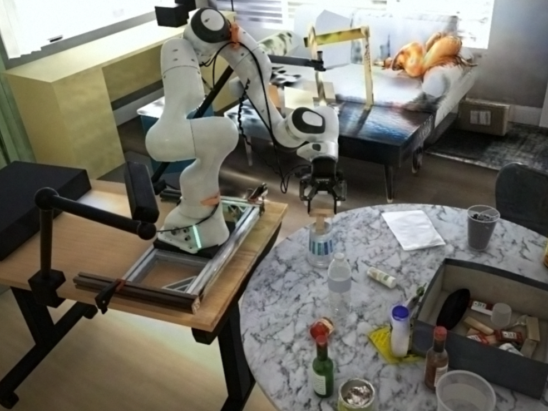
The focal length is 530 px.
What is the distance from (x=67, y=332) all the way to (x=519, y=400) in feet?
6.393

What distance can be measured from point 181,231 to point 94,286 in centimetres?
29.3

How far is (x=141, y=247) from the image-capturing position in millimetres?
1727

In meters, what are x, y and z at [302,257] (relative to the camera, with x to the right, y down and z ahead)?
(0.093, 0.168, 1.699)

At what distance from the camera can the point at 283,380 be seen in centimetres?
129.5

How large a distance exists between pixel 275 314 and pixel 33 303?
124.6 cm

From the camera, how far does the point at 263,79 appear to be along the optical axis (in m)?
1.607

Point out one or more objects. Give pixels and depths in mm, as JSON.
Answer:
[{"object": "dark filled plastic cup", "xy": [479, 237], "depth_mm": 1627}, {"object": "large clear container", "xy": [467, 384], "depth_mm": 1122}, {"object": "clear plastic water bottle", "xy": [337, 274], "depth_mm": 1378}, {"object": "open round can", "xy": [363, 396], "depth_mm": 1180}, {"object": "white bottle", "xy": [401, 335], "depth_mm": 1271}, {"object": "green bottle", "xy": [322, 367], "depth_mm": 1188}]

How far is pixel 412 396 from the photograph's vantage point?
1228 mm

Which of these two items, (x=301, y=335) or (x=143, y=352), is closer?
(x=301, y=335)

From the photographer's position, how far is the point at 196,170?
4.915 ft

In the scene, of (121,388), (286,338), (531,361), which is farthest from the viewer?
(121,388)

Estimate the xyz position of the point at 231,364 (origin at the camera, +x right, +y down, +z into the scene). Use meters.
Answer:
(-0.153, 0.575, 1.909)

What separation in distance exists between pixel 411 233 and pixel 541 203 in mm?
639

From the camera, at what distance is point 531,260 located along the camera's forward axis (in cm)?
160.4

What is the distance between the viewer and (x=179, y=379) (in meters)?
2.259

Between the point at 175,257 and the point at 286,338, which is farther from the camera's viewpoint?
the point at 175,257

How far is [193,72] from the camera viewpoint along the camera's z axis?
147.1cm
